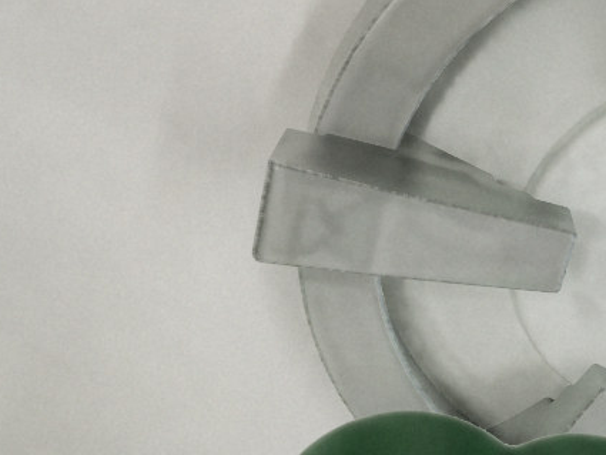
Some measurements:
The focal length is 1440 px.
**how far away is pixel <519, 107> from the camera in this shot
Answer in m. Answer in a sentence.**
Pixel <519, 107> is at a depth of 0.220 m.

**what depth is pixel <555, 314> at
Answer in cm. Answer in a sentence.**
Pixel <555, 314> lies at roughly 22.9 cm from the camera.

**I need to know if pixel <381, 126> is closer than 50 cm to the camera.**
yes

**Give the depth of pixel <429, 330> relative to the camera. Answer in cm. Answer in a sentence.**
From the viewpoint of this photo, pixel <429, 330> is 24.4 cm away.

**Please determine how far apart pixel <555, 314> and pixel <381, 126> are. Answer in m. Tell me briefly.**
Straight-line distance, pixel <555, 314> to pixel <381, 126>: 0.042 m.

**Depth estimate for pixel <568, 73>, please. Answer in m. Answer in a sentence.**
Along the camera's viewing axis, pixel <568, 73> is 0.216 m out.

